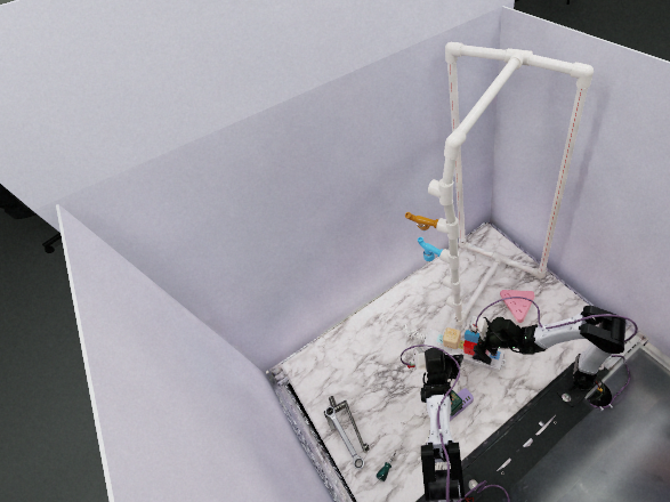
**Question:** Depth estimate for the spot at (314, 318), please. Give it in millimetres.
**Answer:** Maybe 1579 millimetres.

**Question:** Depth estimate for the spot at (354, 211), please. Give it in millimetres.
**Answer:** Maybe 1336 millimetres.

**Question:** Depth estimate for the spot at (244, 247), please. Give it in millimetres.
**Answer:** Maybe 1226 millimetres.

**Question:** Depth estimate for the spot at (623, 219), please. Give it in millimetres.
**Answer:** Maybe 1073 millimetres.

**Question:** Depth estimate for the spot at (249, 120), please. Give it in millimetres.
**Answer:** Maybe 1005 millimetres.

